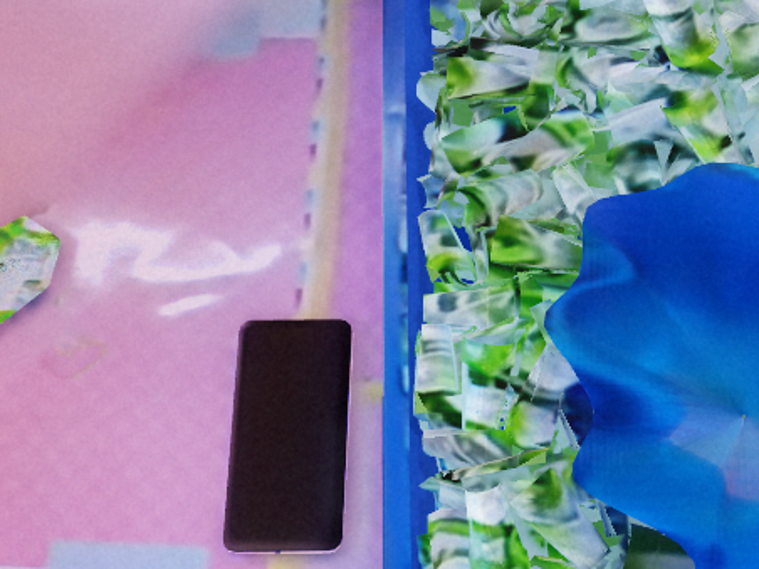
<question>How wide is the black phone @ x=303, y=484 from the gripper's point of view?</question>
<answer>0.080 meters</answer>
<question>Longest visible extent of the black phone @ x=303, y=484?</question>
<answer>0.166 meters</answer>
<question>What's the z-distance of the black phone @ x=303, y=484 from the camera?</question>
<answer>0.784 meters</answer>
